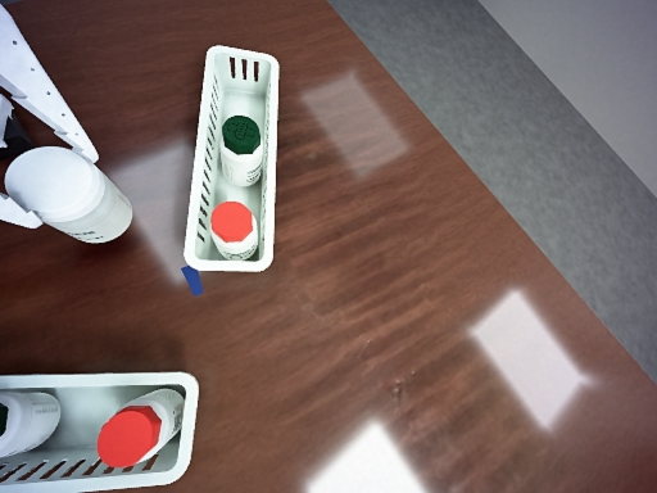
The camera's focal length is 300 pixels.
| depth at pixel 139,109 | 36 cm |
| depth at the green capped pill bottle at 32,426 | 23 cm |
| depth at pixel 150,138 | 36 cm |
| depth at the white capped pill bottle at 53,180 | 16 cm |
